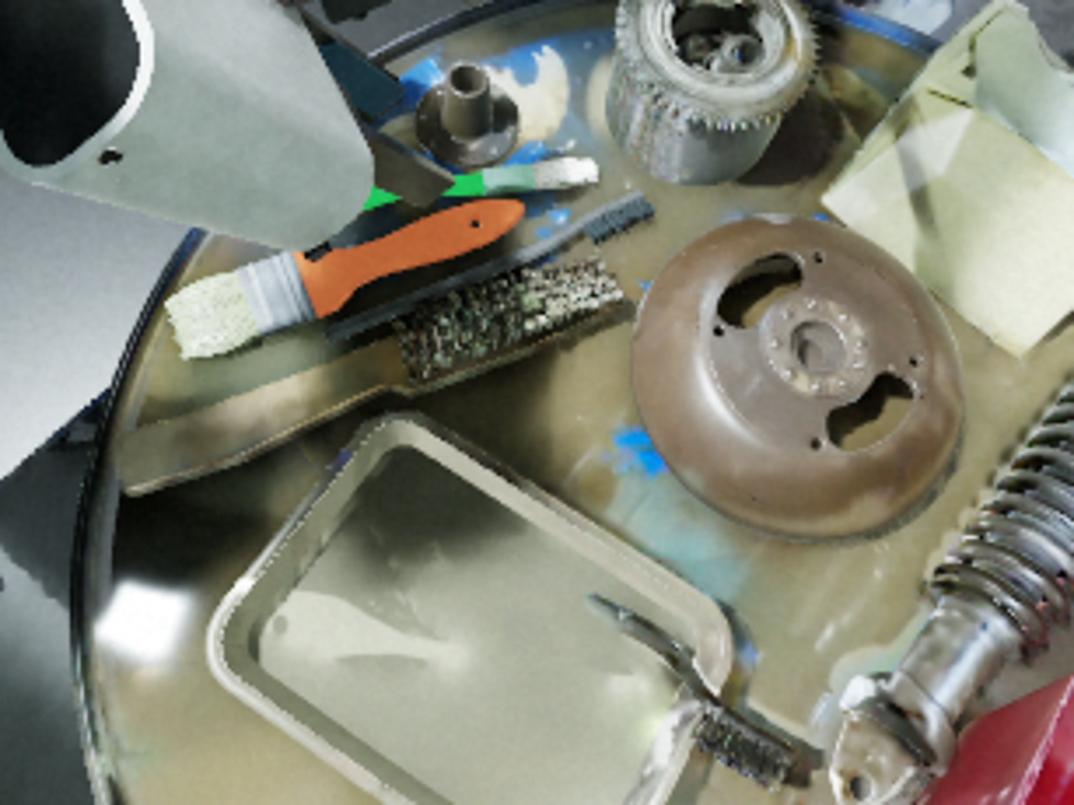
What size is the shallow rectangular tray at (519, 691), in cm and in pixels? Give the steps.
Actual size ≈ 17.5 cm
Edge pixels: (283, 526), (673, 787)
Size in the image = √((673 − 283)² + (787 − 526)²) = 469 px
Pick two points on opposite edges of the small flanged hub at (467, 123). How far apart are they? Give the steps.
Actual size ≈ 5.4 cm
Edge pixels: (432, 87), (501, 157)
Size in the image = √((501 − 432)² + (157 − 87)²) = 98 px
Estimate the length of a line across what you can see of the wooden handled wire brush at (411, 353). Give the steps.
Actual size ≈ 22.5 cm
Edge pixels: (112, 465), (610, 280)
Size in the image = √((610 − 112)² + (465 − 280)²) = 531 px
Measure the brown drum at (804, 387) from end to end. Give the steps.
Actual size ≈ 15.7 cm
Edge pixels: (673, 255), (919, 502)
Size in the image = √((919 − 673)² + (502 − 255)²) = 349 px
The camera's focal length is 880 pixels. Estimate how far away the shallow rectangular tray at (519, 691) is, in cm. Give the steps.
Distance = focal length × actual size / size in the image = 880 × 17.5 / 469 = 32.8 cm
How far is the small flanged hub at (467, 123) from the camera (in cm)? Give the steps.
Distance = focal length × actual size / size in the image = 880 × 5.4 / 98 = 48.5 cm
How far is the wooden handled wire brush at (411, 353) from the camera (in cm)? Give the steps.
Distance = focal length × actual size / size in the image = 880 × 22.5 / 531 = 37.3 cm
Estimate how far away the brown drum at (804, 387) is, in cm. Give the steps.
Distance = focal length × actual size / size in the image = 880 × 15.7 / 349 = 39.6 cm
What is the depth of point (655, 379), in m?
0.394
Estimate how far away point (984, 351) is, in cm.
45.2
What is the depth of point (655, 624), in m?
0.353
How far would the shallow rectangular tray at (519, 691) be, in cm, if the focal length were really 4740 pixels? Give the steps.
Distance = focal length × actual size / size in the image = 4740 × 17.5 / 469 = 176.9 cm
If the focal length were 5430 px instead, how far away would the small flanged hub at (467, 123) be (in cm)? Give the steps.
Distance = focal length × actual size / size in the image = 5430 × 5.4 / 98 = 299.2 cm
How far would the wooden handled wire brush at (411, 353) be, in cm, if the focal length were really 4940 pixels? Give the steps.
Distance = focal length × actual size / size in the image = 4940 × 22.5 / 531 = 209.3 cm
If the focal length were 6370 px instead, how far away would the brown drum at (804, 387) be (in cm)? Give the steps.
Distance = focal length × actual size / size in the image = 6370 × 15.7 / 349 = 286.6 cm
